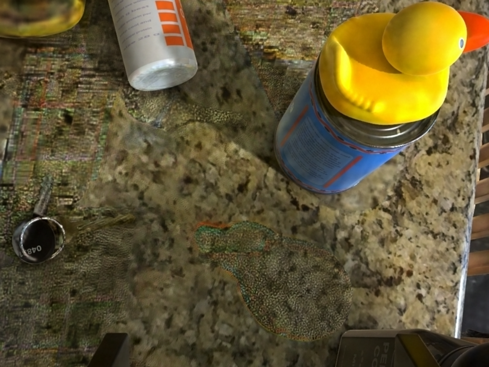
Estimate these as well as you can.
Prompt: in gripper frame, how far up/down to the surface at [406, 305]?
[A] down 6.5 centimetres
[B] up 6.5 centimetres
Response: A

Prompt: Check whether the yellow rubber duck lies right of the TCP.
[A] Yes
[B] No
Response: A

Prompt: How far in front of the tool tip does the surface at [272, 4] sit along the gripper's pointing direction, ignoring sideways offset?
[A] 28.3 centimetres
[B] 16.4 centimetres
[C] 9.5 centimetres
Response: A

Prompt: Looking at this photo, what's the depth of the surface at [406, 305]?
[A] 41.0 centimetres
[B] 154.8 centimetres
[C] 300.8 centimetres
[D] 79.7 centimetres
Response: A

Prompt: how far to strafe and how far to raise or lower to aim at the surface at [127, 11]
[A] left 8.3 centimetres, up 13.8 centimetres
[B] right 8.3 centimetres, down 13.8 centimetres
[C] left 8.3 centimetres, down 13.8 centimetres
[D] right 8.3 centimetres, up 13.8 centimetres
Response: A

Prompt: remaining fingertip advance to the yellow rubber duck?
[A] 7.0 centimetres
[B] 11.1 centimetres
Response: B

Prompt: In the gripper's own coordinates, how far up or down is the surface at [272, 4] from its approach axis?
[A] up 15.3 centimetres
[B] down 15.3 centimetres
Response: A

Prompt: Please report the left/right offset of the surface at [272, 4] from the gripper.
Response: Right 1.7 centimetres

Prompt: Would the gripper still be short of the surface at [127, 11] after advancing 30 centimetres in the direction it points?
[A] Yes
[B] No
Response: B

